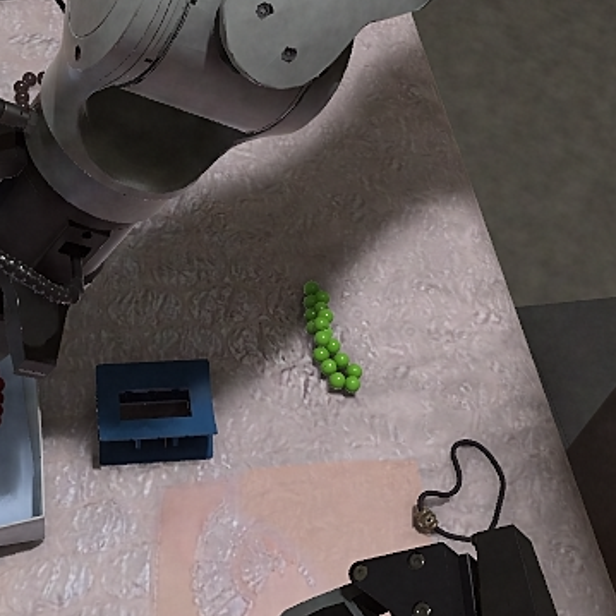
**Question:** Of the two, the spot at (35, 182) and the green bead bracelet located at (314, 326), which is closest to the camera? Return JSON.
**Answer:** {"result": "spot at (35, 182)"}

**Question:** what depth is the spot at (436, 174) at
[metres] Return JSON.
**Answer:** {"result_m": 0.802}

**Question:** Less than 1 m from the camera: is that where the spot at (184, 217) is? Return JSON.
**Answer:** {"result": true}

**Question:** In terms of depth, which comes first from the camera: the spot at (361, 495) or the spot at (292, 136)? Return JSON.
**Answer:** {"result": "spot at (361, 495)"}

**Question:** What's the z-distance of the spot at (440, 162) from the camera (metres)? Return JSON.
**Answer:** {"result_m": 0.809}

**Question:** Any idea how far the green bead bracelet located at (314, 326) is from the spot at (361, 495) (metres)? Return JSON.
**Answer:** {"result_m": 0.107}

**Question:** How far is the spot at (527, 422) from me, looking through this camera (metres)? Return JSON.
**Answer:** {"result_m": 0.701}

